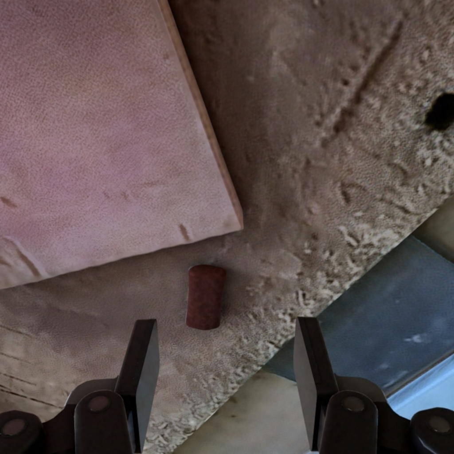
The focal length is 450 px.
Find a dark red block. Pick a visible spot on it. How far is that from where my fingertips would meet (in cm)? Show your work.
Where the fingertips would meet: at (226, 334), depth ≈ 15.9 cm
Dark red block: at (205, 284), depth ≈ 23.2 cm
Forward = object depth - fingertip depth = 23.2 - 15.9 = 7.3 cm
Right of the fingertips ≈ -1.1 cm
Down from the fingertips ≈ -0.8 cm
Total distance = √(forward² + right² + down²) = √(7.3² + (-1.1)² + (-0.8)²) = 7.4 cm
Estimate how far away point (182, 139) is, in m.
0.180
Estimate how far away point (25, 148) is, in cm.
18.3
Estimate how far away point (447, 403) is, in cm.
33.5
